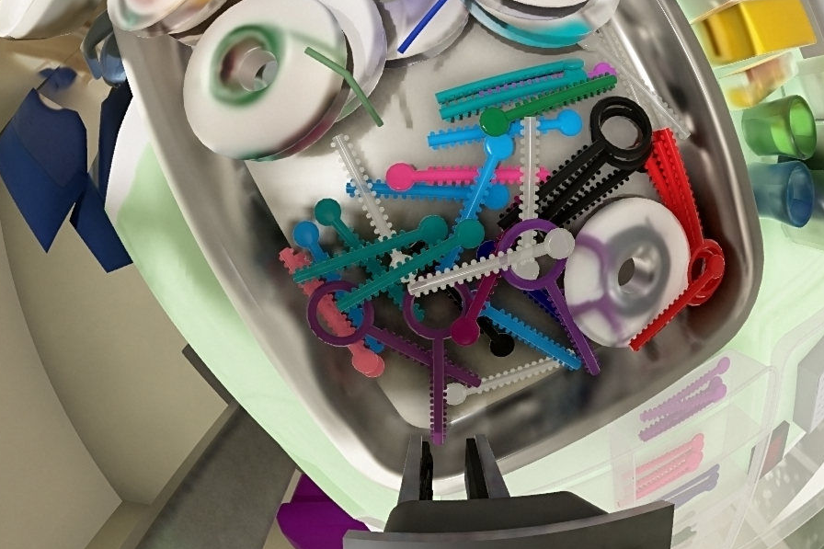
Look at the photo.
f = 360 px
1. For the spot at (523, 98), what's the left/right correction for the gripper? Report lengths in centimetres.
2.8 cm right
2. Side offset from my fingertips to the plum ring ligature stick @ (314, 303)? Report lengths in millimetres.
51 mm left
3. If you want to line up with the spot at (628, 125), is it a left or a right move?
right
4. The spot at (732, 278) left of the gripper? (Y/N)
N
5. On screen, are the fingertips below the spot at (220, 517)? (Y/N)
N
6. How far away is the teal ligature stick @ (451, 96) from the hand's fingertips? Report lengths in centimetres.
13.1 cm
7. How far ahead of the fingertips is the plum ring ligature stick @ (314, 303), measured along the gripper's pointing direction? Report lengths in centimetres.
1.9 cm
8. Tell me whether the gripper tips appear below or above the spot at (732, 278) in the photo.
below
